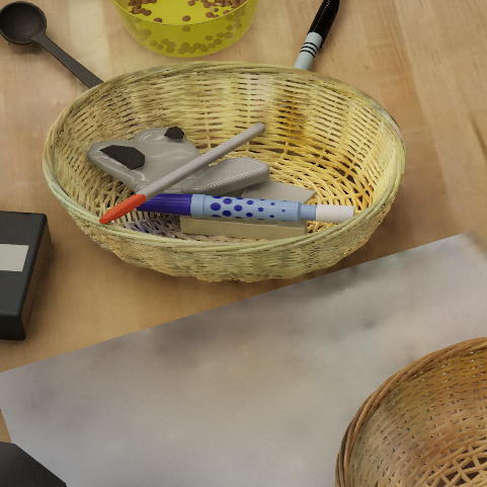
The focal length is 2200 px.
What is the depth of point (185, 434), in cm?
136.0
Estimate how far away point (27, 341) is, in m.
1.413
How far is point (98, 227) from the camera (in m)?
1.395
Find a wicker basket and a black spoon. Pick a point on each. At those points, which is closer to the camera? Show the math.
Wicker basket: pixel (343, 242), depth ≈ 140.4 cm
Black spoon: pixel (13, 23), depth ≈ 159.8 cm
Depths: 140.4 < 159.8
Closer to the camera: wicker basket
